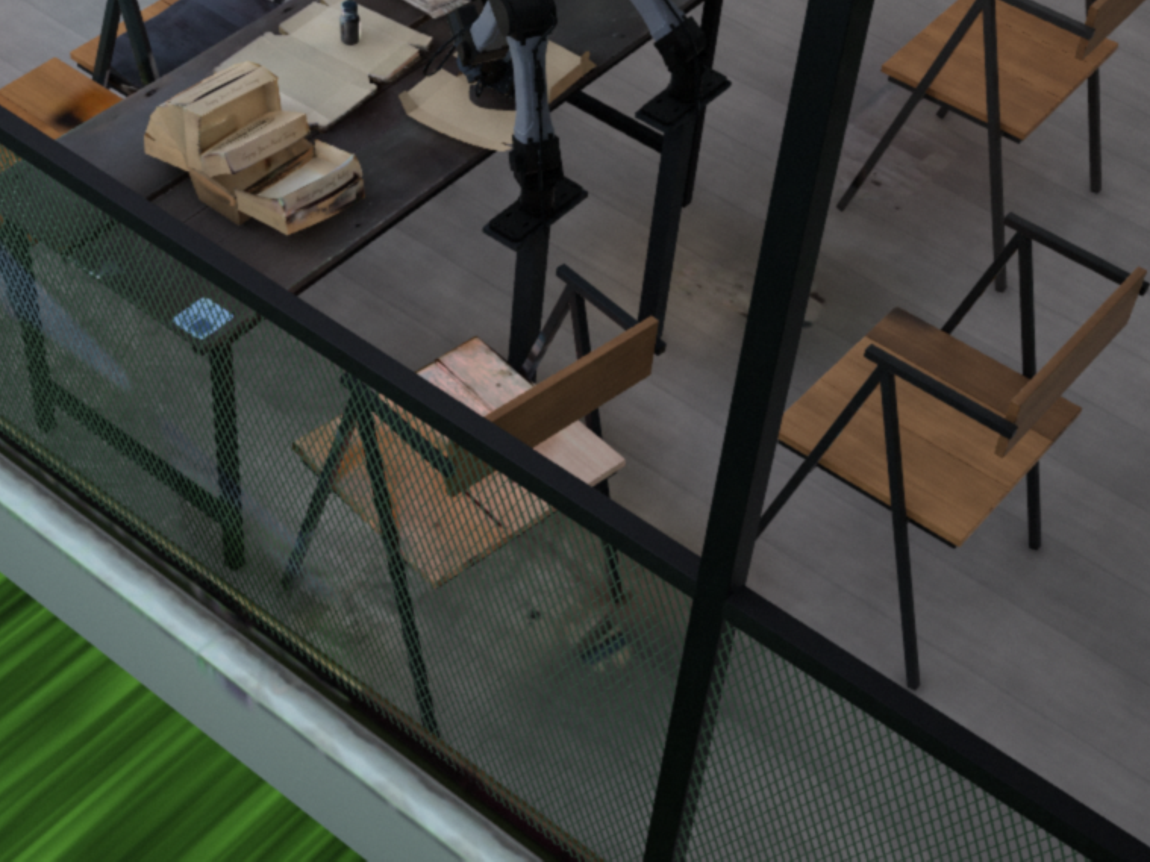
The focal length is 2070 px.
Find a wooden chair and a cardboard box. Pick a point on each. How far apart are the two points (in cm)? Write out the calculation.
Wooden chair: pixel (596, 384), depth ≈ 345.2 cm
Cardboard box: pixel (268, 152), depth ≈ 371.8 cm
Offset in the image plane ≈ 71.0 cm
Depth offset = 371.8 - 345.2 = 26.6 cm
Distance = √(offset in the image plane² + depth offset²) = √(71.0² + 26.6²) = 75.8 cm
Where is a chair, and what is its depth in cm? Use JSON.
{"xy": [1025, 74], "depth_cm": 458.4}
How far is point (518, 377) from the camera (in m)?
3.869
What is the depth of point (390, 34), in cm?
416.0
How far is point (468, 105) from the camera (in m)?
4.037
